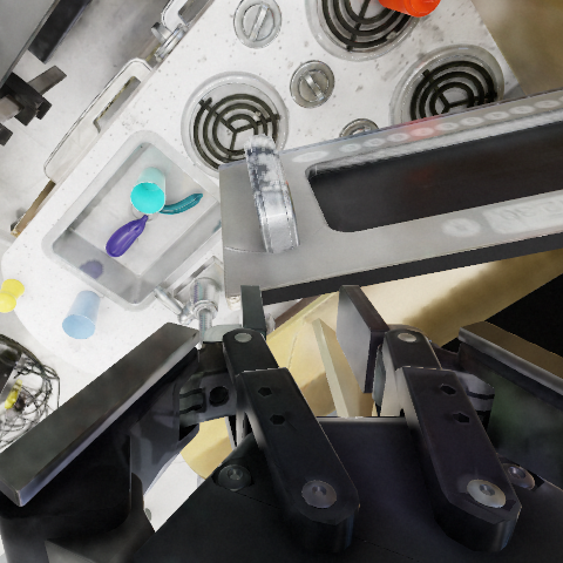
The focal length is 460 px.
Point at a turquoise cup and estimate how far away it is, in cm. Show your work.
Position in the image: (144, 189)
Edge pixels: (147, 168), (147, 214)
Apparent size = 214 − 168 = 46 px
True size ≈ 6.9 cm
Depth = focal length × true size ÷ apparent size = 460 × 6.9 ÷ 46 = 69.0 cm
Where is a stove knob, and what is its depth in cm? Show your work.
Position in the image: (259, 19)
Edge pixels: (241, 26), (273, 16)
Apparent size = √((273 − 241)² + (26 − 16)²) = 34 px
True size ≈ 3.5 cm
Depth = focal length × true size ÷ apparent size = 460 × 3.5 ÷ 34 = 47.4 cm
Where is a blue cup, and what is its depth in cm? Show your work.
Position in the image: (88, 312)
Edge pixels: (73, 337), (95, 293)
Apparent size = √((95 − 73)² + (337 − 293)²) = 49 px
True size ≈ 7.4 cm
Depth = focal length × true size ÷ apparent size = 460 × 7.4 ÷ 49 = 69.5 cm
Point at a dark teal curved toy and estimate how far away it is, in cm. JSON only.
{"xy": [171, 210], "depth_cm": 69.4}
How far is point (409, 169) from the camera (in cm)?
29.8
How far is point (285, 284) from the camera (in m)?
0.21
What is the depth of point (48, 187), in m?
0.79
